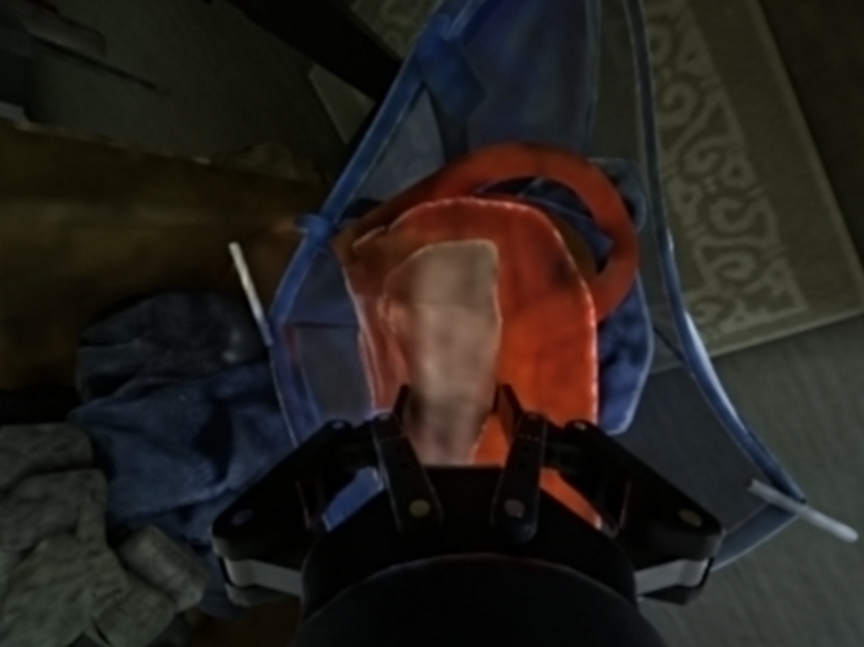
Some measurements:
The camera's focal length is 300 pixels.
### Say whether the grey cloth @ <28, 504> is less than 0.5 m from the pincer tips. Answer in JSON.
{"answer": true}

